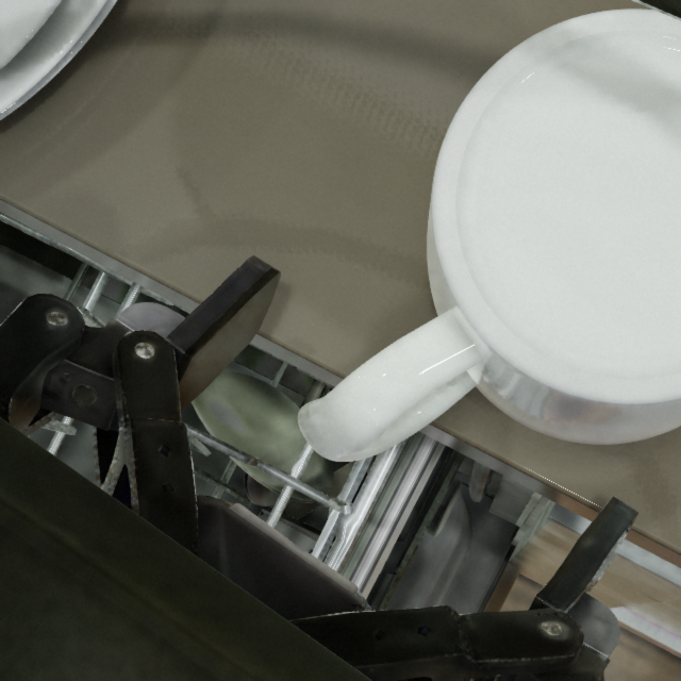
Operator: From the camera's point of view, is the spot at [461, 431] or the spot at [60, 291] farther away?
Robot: the spot at [60, 291]
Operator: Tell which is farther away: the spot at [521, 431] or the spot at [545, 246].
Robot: the spot at [521, 431]
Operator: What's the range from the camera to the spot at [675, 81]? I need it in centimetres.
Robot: roughly 48 centimetres
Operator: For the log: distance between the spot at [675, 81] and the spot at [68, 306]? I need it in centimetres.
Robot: roughly 13 centimetres
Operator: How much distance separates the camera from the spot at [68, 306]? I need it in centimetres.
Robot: roughly 48 centimetres
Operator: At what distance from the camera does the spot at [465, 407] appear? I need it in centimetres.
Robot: roughly 57 centimetres
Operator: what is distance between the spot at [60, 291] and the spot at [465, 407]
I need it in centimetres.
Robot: roughly 76 centimetres
